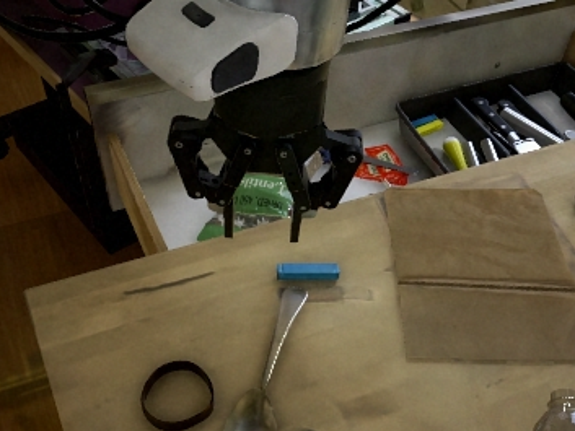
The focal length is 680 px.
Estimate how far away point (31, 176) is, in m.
1.987
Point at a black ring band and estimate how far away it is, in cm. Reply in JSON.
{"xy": [194, 422], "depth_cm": 51.4}
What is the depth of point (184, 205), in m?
0.937
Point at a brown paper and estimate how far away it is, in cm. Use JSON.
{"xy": [453, 256], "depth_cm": 63.9}
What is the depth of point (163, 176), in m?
0.970
